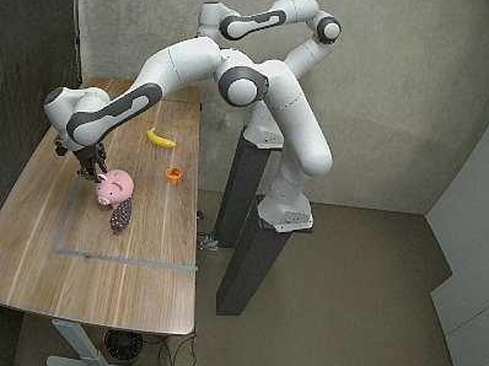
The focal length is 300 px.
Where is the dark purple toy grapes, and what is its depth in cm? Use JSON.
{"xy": [118, 213], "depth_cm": 94.9}
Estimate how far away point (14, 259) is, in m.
0.812
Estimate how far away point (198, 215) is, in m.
2.191
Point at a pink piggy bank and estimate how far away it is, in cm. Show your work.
Position in the image: (118, 190)
Edges: (96, 195), (132, 184)
Size in pixels = sqrt((132 - 96)^2 + (195 - 184)^2) = 38 px
Physical size ≈ 13.0 cm
Depth = focal length * physical size / size in pixels = 300 * 13.0 / 38 = 102.6 cm
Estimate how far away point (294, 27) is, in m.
1.520
